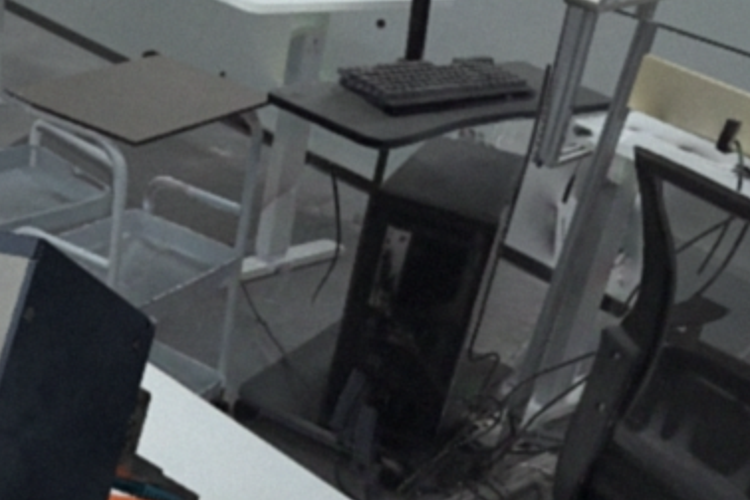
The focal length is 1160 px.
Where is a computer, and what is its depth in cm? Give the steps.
Position in the image: (447, 229)
Endpoints: (351, 286), (473, 323)
Span in the image = sqrt((473 - 351)**2 + (323 - 286)**2) = 127 px
Real span ~ 22.3 cm
Depth = focal length * real span / span in the image = 1160 * 22.3 / 127 = 203.7 cm
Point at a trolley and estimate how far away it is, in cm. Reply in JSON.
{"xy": [161, 284], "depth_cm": 200.9}
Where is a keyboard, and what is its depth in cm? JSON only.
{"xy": [375, 88], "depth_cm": 175.6}
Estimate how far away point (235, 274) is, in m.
2.072
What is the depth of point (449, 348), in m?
2.028
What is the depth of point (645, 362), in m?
1.534
